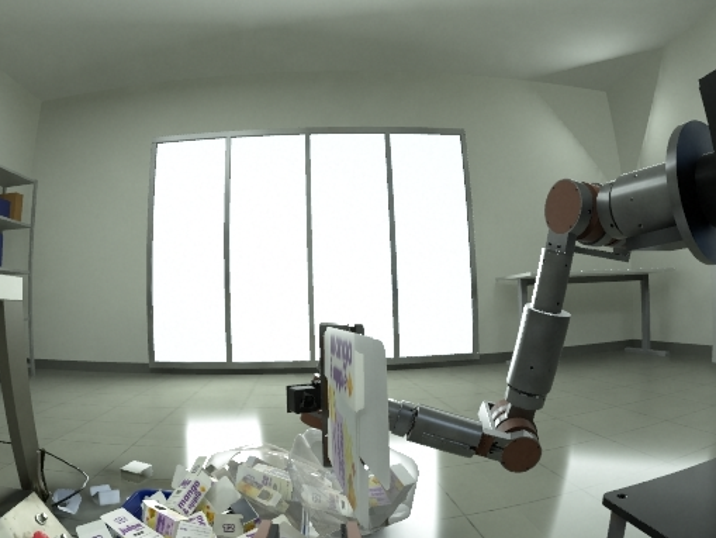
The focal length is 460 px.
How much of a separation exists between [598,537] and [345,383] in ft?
3.443

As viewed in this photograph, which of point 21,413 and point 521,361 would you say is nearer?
point 521,361

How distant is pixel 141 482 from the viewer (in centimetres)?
131.6

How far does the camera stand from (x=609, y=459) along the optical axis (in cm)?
137.5

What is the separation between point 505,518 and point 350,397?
110.3cm

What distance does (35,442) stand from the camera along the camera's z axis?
76.1 centimetres

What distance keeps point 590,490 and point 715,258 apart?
1048mm

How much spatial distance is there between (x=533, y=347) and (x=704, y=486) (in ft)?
1.038

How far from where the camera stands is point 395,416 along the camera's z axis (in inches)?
24.24

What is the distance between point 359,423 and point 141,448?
1857mm

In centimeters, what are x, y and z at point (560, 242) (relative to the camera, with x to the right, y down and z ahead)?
(29.2, -3.8, 61.3)

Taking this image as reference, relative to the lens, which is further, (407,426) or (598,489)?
(598,489)

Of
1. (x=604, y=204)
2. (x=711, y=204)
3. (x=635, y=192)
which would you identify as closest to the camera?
(x=711, y=204)

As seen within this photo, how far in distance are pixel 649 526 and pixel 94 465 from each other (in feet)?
5.754

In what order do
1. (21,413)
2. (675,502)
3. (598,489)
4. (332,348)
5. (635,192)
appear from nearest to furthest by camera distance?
(332,348)
(675,502)
(635,192)
(21,413)
(598,489)

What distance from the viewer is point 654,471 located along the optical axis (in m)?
1.193

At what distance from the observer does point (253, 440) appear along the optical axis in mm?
1910

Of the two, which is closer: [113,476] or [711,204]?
[711,204]

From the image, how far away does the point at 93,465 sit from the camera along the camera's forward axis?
1.413 metres

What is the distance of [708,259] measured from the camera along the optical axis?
0.415 m

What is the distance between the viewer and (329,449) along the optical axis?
323mm

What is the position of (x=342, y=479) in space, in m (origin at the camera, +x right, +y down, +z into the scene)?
(-0.009, 0.135, 0.271)

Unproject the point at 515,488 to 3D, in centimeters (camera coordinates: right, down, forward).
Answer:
(50.4, 68.7, 126.7)
